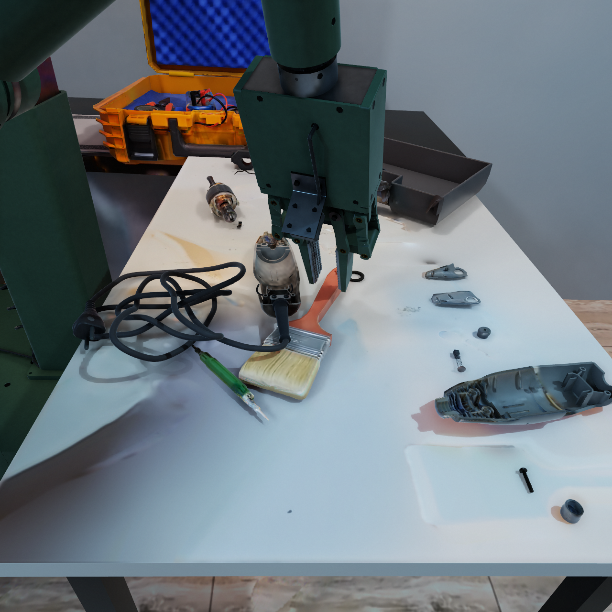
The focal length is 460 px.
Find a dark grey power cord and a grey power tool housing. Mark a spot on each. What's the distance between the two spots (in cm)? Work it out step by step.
Dark grey power cord: at (93, 324), depth: about 42.1 cm
Grey power tool housing: at (286, 291), depth: about 47.9 cm
Offset across the image: about 17.8 cm
Depth offset = 47.9 - 42.1 = 5.8 cm
Straight-line distance = sqrt(offset across the image^2 + depth offset^2) = sqrt(17.8^2 + 5.8^2) = 18.7 cm
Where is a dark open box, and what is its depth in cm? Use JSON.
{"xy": [435, 172], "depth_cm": 81.9}
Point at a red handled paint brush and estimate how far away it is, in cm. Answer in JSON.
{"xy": [296, 369], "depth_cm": 39.2}
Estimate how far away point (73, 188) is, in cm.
81.5
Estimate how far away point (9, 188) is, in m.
0.743
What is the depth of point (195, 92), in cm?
86.4
